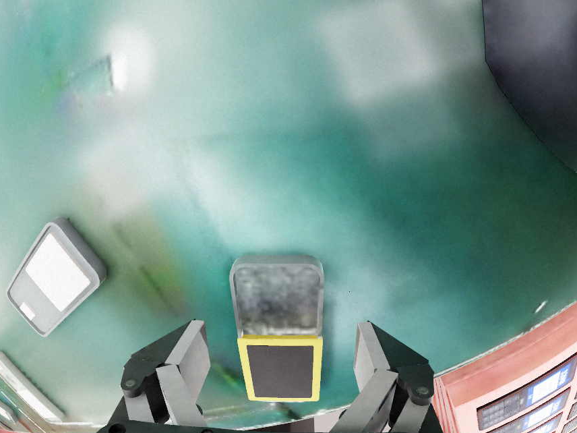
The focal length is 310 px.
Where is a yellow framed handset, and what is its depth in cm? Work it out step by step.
Pixel: (292, 340)
Endpoints: (236, 328), (322, 328)
Apparent size = 322 - 236 = 86 px
Actual size ~ 4.8 cm
Distance = focal length * actual size / apparent size = 310 * 4.8 / 86 = 17.3 cm
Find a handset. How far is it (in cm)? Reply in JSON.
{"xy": [5, 413], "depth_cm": 27.1}
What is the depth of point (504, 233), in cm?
15.6
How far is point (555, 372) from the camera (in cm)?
22.5
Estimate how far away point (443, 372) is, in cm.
20.4
